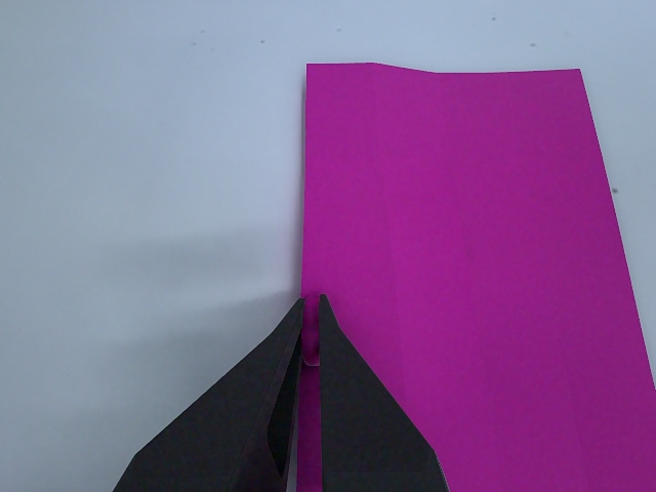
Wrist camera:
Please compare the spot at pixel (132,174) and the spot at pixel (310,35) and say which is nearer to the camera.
spot at pixel (132,174)
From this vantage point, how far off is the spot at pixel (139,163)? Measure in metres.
0.15
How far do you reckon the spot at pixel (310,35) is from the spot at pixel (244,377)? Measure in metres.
0.25
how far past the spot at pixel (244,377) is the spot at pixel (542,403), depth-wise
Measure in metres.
0.06
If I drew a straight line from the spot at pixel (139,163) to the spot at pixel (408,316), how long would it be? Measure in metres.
0.21
